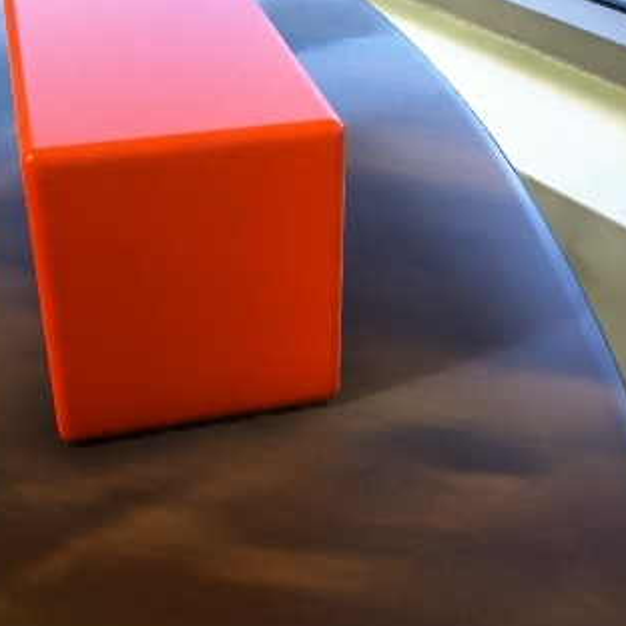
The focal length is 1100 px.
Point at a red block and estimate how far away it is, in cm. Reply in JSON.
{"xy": [137, 207], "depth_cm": 9.5}
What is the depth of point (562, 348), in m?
0.12
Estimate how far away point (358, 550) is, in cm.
9.6
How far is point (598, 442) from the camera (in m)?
0.11
